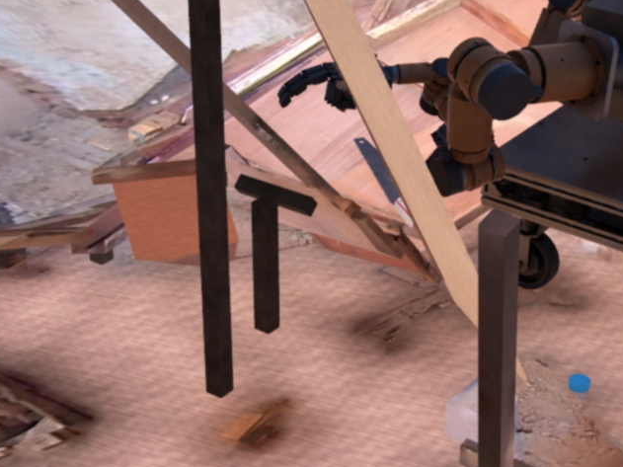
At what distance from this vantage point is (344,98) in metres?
3.606

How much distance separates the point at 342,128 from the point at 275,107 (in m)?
0.226

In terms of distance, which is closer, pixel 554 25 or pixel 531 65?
pixel 531 65

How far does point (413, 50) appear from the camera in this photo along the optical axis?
4.893 m

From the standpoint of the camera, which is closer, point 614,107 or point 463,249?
point 463,249

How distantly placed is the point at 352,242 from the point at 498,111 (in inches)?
26.87

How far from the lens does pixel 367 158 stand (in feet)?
14.144

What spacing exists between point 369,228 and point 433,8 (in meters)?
1.631

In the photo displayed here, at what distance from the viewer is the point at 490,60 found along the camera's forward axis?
3294mm

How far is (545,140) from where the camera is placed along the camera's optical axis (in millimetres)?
3832

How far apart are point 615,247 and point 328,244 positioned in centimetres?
86.8

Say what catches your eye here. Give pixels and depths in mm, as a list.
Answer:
- light tan wooden board (339, 30): 3203 mm

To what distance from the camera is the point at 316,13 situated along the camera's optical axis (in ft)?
10.990

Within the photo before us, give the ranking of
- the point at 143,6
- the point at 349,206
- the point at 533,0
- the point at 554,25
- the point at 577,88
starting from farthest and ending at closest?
the point at 533,0, the point at 554,25, the point at 349,206, the point at 577,88, the point at 143,6

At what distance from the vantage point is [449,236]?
3.398m

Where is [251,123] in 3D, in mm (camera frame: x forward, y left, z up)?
(3497, 143, 260)

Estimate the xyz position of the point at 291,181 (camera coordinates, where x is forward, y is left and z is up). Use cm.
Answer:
(356.3, 4.8, 12.7)

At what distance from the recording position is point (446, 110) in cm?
366.5
